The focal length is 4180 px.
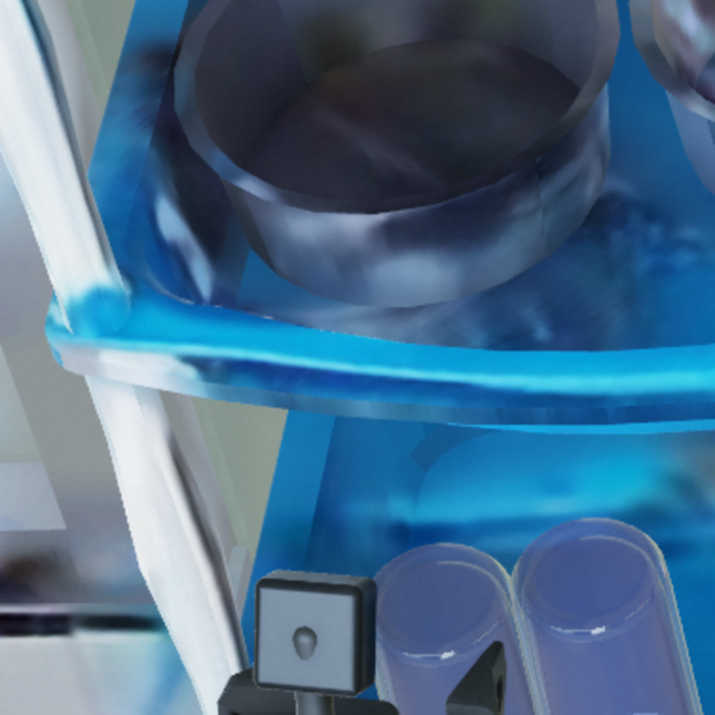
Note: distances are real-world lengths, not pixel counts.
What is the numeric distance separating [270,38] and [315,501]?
0.236 metres

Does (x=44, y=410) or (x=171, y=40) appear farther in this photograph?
(x=44, y=410)

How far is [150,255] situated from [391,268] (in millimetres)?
90

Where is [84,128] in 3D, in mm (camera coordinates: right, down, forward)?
(-110, -93, 1691)

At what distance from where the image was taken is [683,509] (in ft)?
6.025

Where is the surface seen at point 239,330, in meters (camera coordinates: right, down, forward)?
(-0.042, -0.009, 1.493)

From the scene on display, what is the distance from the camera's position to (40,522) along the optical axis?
185.8 cm

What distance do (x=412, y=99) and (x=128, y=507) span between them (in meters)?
0.205

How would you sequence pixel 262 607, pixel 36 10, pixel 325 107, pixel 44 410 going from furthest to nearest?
pixel 44 410 → pixel 325 107 → pixel 262 607 → pixel 36 10

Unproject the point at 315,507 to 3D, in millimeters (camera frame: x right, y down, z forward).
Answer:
(-18, 64, 1783)

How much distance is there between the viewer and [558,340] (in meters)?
1.558

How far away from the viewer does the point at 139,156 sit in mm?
1566

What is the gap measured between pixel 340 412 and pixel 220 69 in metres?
0.204

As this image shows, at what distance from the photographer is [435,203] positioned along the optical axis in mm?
1519

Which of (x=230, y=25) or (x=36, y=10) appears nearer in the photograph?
(x=36, y=10)

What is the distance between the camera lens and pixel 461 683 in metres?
1.598

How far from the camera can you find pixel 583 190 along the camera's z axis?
157.7 centimetres

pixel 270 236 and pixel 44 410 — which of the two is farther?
pixel 44 410

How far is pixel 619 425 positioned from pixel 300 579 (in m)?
0.131

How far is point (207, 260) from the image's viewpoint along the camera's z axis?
1597mm

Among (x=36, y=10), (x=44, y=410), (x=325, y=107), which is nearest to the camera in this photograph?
(x=36, y=10)

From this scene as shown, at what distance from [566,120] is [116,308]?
0.181 metres

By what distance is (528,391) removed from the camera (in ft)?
4.745
